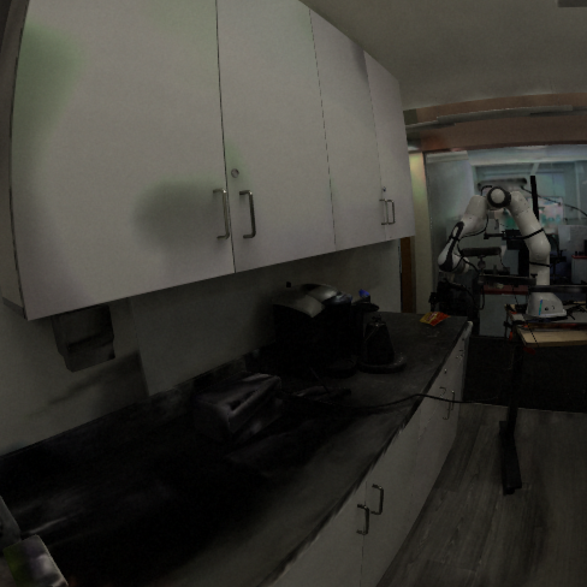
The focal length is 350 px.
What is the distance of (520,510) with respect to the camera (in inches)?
50.46

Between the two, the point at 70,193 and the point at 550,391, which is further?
the point at 550,391

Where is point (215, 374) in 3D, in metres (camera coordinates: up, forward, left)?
(-0.275, 1.154, 0.261)

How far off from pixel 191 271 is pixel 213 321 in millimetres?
497

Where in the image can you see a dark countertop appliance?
(214, 407)

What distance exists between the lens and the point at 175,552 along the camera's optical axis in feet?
1.644

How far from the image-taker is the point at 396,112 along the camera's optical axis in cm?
164.6

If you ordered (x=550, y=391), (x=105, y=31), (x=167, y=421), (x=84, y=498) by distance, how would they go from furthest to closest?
(x=550, y=391) → (x=167, y=421) → (x=84, y=498) → (x=105, y=31)

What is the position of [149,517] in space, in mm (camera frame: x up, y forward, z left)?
(-468, 588, 294)

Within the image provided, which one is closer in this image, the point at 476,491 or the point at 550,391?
the point at 476,491

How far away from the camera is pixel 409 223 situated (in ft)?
5.833

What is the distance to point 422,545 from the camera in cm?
124.9

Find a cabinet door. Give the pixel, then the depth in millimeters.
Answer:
[271, 169], 868 millimeters

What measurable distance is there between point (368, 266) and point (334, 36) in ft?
4.410

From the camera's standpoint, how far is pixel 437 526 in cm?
134.6

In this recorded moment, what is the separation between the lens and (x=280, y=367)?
4.356ft

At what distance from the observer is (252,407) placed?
895 millimetres

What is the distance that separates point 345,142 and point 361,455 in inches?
40.16

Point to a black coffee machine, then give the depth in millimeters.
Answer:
[312,326], 1193 millimeters

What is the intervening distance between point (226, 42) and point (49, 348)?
2.856 ft
